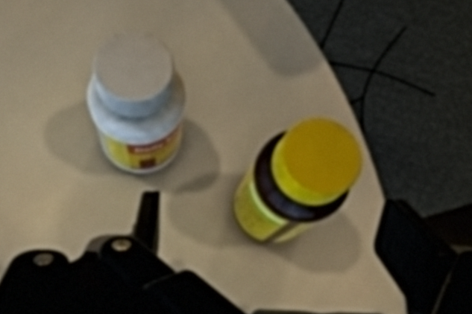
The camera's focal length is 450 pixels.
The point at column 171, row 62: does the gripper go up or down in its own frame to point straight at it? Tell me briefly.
It's up.
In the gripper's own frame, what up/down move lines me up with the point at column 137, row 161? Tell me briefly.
It's 2.5 cm down.
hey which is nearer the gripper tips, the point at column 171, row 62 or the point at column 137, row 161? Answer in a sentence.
Given the point at column 171, row 62 and the point at column 137, row 161, the closer one to the gripper is the point at column 171, row 62.
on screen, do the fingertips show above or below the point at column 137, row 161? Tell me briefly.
In the frame, the fingertips are below the point at column 137, row 161.
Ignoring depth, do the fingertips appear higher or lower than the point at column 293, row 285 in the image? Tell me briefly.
The fingertips are higher in the image.
